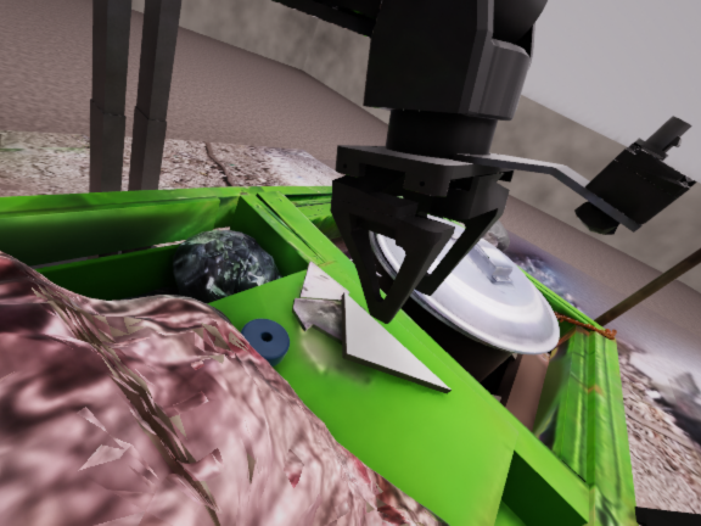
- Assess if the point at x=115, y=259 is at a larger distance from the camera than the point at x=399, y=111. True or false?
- True.
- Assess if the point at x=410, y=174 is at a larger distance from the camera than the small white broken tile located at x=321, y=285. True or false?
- False.
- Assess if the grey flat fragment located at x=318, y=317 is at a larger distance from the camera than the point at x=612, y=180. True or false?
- True.
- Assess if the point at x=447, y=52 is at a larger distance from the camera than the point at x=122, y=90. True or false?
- False.
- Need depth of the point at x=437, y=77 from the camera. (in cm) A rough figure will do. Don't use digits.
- Fourteen centimetres.
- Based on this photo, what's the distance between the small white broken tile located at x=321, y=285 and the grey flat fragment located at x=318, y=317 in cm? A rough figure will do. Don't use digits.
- Four centimetres.
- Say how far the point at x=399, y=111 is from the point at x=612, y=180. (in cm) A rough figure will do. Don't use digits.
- Ten centimetres.
